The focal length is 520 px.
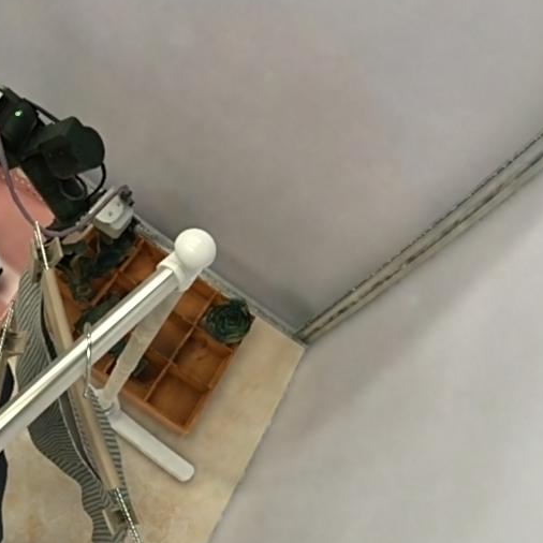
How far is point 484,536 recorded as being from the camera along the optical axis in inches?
12.45

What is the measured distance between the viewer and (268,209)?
89.1 centimetres

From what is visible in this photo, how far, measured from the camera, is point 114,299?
33.88 inches

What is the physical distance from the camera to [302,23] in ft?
2.02

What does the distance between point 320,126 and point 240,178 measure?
19.6cm

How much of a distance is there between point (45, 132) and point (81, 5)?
11.31 inches

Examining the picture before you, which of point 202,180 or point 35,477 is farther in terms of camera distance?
point 202,180

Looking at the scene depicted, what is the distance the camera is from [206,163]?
874 mm

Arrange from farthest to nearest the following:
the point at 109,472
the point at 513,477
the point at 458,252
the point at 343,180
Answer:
the point at 343,180 → the point at 458,252 → the point at 109,472 → the point at 513,477

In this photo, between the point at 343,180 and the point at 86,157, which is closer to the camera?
the point at 86,157

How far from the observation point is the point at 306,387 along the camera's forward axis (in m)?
0.90

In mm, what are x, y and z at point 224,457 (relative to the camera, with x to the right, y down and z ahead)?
(-82, 329, 871)

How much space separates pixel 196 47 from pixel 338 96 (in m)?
0.23

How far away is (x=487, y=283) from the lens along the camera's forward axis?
55.0 centimetres

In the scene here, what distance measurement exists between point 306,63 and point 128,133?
1.311 ft

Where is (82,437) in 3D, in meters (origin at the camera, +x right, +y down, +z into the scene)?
(-0.162, 0.144, 0.410)

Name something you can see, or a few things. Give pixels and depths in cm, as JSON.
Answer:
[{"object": "dark green cloth roll", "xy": [225, 316], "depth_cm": 91.4}, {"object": "white clothes rack", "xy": [106, 331], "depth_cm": 33.5}]

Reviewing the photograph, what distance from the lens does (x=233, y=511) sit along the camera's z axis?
802 millimetres
